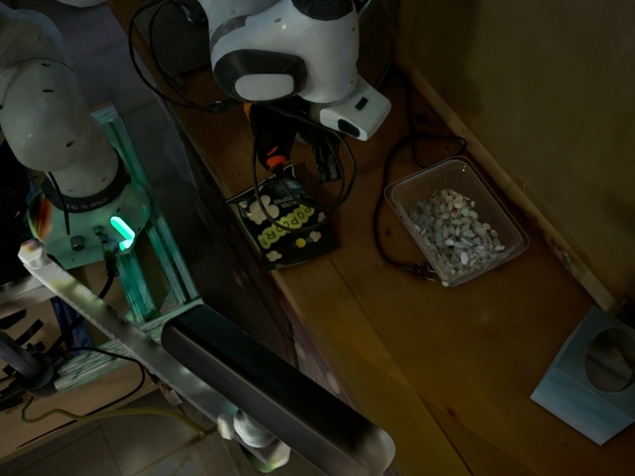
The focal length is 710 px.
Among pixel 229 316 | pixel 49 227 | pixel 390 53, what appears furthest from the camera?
pixel 229 316

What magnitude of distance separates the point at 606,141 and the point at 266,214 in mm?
443

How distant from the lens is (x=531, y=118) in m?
1.013

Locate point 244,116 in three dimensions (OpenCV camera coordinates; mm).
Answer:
(-130, -217, 1262)

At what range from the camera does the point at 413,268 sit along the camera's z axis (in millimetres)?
1085

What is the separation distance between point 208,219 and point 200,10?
691 mm

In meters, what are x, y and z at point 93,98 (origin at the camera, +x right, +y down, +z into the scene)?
(-0.771, -0.479, 2.434)

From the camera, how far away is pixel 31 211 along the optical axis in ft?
3.845

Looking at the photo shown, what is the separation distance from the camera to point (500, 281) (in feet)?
3.582

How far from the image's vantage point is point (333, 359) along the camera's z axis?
40.90 inches

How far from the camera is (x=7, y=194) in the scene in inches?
42.37

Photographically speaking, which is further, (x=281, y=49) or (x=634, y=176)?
(x=634, y=176)

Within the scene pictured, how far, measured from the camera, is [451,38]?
3.630 feet

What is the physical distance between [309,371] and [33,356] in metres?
0.634

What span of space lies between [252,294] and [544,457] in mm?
1013

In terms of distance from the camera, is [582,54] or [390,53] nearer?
[582,54]

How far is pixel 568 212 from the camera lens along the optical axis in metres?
1.029

